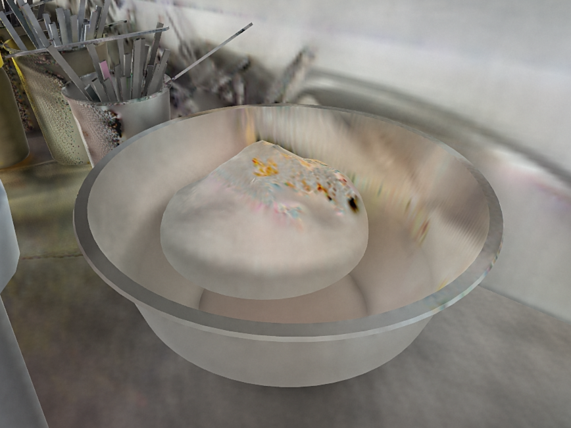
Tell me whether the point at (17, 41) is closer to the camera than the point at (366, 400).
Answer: No
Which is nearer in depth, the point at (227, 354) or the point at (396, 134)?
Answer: point at (227, 354)
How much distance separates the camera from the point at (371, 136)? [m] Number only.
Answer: 0.317
